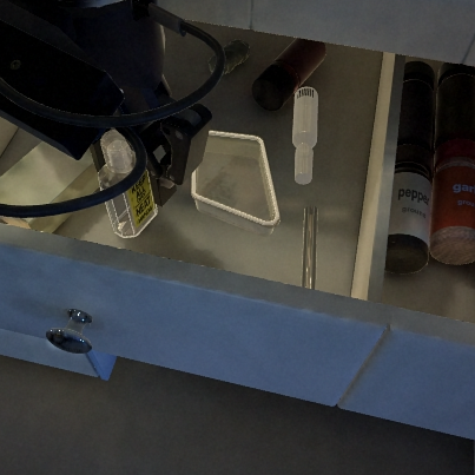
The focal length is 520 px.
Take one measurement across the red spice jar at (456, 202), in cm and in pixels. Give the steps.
Real size ≈ 10.0 cm
Opposite edges: (456, 155), (456, 265)
Size in pixels = 265 - 155 = 110 px
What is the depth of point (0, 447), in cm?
109.0
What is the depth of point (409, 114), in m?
0.481
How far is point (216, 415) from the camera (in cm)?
113.3
